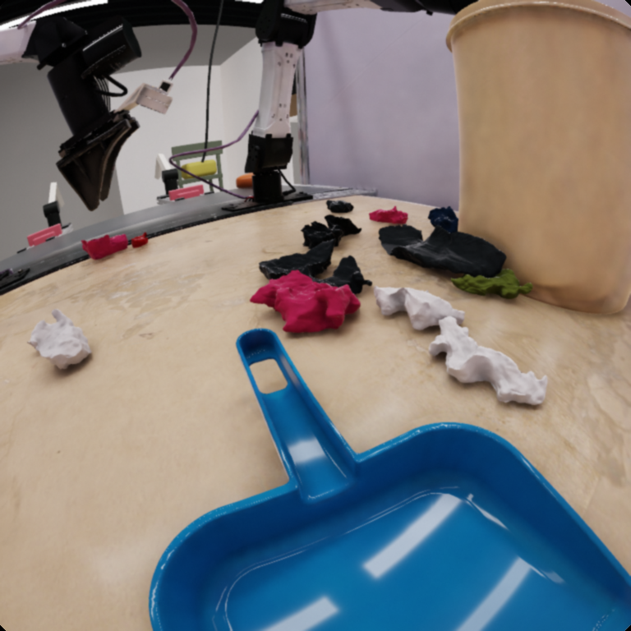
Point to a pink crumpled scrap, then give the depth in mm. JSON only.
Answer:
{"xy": [283, 295], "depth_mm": 181}

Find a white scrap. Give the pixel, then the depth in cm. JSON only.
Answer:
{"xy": [54, 346], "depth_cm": 14.4}

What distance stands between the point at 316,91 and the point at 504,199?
0.83m

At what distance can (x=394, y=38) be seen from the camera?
49.5 centimetres

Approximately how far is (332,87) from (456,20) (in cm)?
68.4

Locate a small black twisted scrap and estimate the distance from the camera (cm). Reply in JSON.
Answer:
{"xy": [316, 236], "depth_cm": 31.4}

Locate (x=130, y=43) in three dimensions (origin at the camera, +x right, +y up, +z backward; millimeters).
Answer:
(-214, 314, -203)

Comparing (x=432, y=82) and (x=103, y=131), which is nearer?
(x=103, y=131)

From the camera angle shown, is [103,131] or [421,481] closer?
[421,481]

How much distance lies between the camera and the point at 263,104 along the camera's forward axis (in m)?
0.48

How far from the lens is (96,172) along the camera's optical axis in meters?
0.28

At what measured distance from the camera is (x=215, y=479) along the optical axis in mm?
97

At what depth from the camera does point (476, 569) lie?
0.193 feet

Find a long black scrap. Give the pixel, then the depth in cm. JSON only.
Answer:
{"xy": [441, 249], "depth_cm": 25.6}

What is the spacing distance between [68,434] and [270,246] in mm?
281

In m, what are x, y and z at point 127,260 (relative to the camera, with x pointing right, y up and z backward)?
(-0.252, 0.073, -0.352)

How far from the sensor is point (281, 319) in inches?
7.75

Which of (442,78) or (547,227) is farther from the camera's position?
(442,78)

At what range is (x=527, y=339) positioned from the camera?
0.16 m

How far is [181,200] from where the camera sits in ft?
3.00

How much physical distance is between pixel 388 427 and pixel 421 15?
804 mm
